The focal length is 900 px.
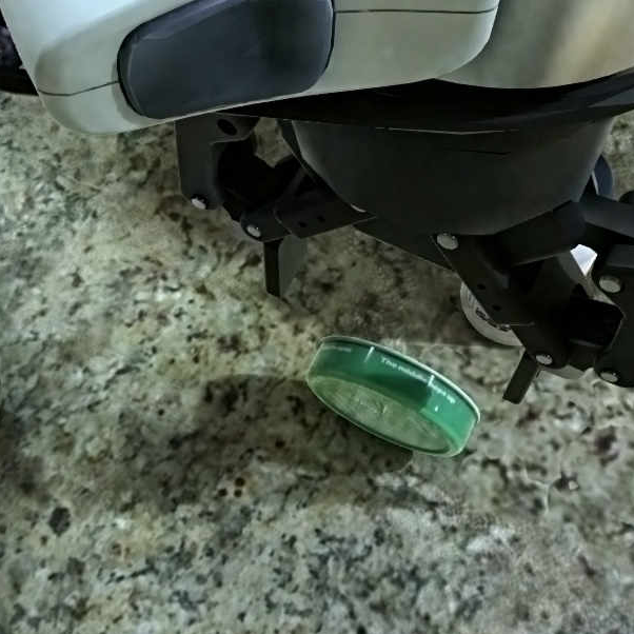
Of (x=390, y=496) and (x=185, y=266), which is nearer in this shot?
(x=390, y=496)

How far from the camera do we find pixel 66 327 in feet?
1.410

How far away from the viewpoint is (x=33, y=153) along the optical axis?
47.4 cm

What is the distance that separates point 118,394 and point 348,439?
0.348ft

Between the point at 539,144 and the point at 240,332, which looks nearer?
the point at 539,144

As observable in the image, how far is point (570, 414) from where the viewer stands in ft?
1.344

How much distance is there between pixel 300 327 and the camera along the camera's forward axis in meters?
0.429

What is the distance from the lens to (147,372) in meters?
0.419

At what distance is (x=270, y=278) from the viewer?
0.309 m

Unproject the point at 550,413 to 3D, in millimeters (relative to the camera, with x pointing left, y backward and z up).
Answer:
(-106, -410, -44)

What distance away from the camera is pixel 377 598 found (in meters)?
0.375

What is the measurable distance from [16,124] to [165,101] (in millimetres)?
382

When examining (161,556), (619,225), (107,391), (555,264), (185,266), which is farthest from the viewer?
(185,266)

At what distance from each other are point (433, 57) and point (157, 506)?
29.7cm

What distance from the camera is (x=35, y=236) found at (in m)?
0.452

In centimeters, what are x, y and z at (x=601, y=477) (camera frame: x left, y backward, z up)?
(-12.6, -39.7, -7.1)

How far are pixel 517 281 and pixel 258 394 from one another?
0.623ft
